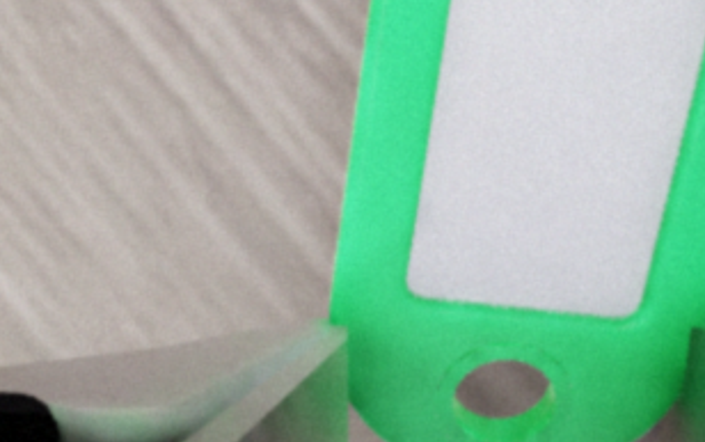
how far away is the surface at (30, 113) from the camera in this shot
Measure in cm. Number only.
13.4
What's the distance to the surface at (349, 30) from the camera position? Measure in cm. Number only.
13.5
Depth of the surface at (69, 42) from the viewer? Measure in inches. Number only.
5.3
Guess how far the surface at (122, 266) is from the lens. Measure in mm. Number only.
131
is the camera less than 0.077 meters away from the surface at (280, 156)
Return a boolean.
false
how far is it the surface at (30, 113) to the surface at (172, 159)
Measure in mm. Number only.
14
